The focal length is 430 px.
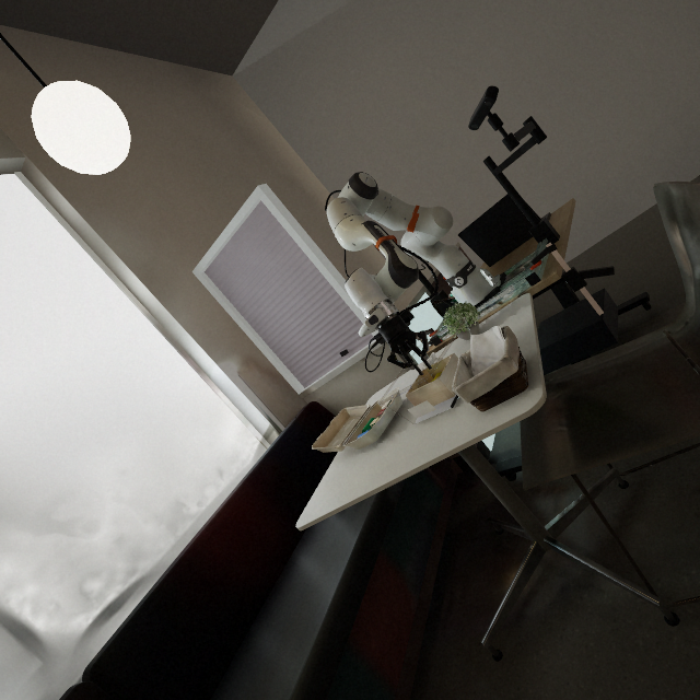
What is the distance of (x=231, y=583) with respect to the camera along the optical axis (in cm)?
154.3

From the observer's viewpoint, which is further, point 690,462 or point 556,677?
point 690,462

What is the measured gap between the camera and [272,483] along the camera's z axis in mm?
1917

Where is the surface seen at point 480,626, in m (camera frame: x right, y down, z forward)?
(0.435, 0.920, 1.418)

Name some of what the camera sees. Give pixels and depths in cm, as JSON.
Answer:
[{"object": "takeout food container", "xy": [348, 426], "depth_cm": 151.0}, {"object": "lined basket", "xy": [510, 381], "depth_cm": 87.0}]

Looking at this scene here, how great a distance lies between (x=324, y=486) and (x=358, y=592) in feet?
1.17

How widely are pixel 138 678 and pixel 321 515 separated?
2.502 ft

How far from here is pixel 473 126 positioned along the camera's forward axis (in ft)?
4.08

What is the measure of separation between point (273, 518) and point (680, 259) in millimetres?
1690

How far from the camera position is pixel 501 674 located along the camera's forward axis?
4.048ft

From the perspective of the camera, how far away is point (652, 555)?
120.7 centimetres

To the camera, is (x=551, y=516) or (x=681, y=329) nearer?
(x=681, y=329)

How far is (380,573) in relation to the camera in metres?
1.52

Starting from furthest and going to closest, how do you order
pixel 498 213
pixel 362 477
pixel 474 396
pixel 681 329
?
pixel 498 213
pixel 681 329
pixel 362 477
pixel 474 396

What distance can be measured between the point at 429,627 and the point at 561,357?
4.749 ft

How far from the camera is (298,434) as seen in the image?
219.0 centimetres

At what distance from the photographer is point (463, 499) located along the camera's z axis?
2084 mm

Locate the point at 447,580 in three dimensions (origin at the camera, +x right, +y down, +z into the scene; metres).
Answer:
(0.392, 0.921, 1.702)
